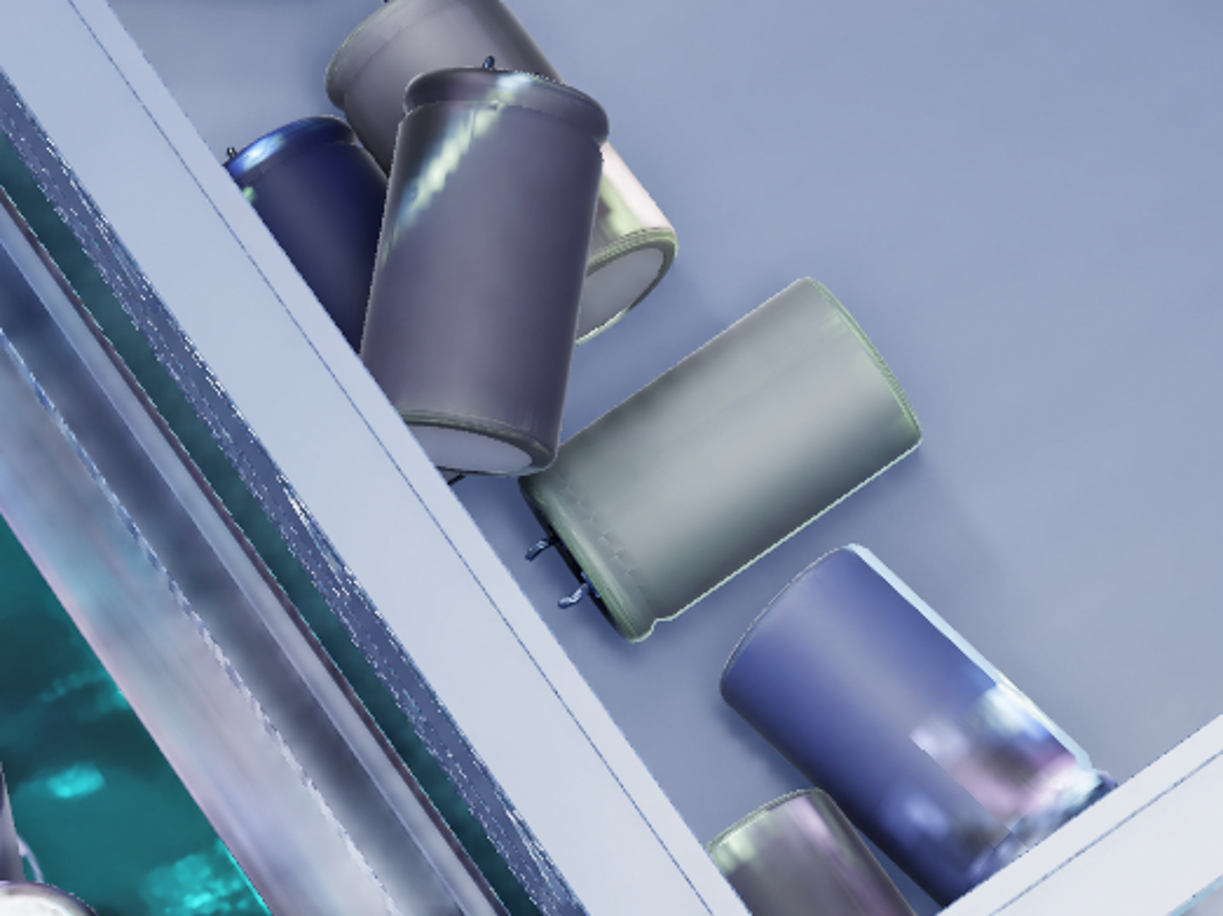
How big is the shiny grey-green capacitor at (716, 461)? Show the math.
Real span ≈ 6.4 cm
Edges: (567, 566), (876, 350)
Apparent span = sqrt((876 - 567)^2 + (566 - 350)^2) = 377 px
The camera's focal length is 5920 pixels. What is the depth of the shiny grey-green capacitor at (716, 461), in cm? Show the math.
Depth = focal length * real span / apparent span = 5920 * 6.4 / 377 = 100.5 cm
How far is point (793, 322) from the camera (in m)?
1.006
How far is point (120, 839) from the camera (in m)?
1.031
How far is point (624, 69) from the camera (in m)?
1.061
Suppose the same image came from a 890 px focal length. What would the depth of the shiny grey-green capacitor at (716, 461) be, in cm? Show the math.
Depth = focal length * real span / apparent span = 890 * 6.4 / 377 = 15.1 cm
